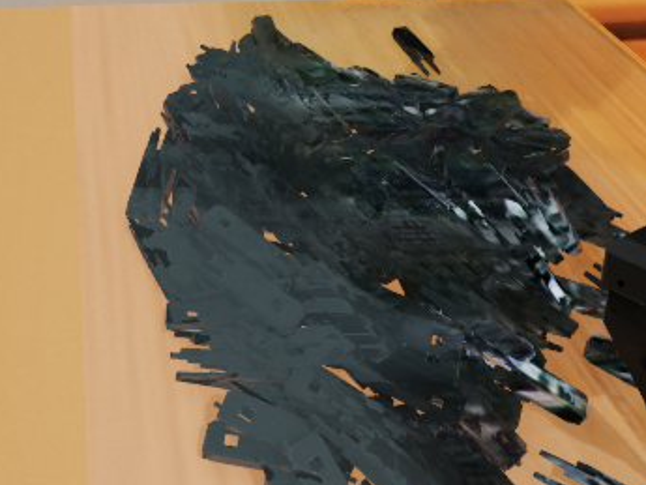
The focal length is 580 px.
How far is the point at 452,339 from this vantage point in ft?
0.780

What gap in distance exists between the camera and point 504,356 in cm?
25.5

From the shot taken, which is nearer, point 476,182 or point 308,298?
point 308,298

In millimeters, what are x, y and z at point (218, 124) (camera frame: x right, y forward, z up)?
(-57, 309, 64)

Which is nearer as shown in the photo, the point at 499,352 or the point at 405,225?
the point at 499,352

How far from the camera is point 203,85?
0.363 m

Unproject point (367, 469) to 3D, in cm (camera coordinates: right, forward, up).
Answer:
(1.5, 20.9, -7.8)

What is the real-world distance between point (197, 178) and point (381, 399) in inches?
5.40

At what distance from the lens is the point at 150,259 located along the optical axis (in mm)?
271

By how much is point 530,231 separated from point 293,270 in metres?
0.116

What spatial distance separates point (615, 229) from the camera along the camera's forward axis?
32.9 cm

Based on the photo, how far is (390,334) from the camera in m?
0.246

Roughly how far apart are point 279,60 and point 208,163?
110 mm

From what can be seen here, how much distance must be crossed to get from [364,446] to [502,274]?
0.349 ft

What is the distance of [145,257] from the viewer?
28.6 cm

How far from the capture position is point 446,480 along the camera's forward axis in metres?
0.220

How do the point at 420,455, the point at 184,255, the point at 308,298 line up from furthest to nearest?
1. the point at 184,255
2. the point at 308,298
3. the point at 420,455

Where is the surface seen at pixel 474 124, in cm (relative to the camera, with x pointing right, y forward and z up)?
(8.5, 32.2, 6.7)

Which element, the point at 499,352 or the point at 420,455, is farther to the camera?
the point at 499,352

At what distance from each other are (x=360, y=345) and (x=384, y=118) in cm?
14.7

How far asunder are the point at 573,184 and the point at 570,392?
138mm

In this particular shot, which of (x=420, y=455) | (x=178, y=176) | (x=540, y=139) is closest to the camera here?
(x=420, y=455)

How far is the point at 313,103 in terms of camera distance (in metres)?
0.349
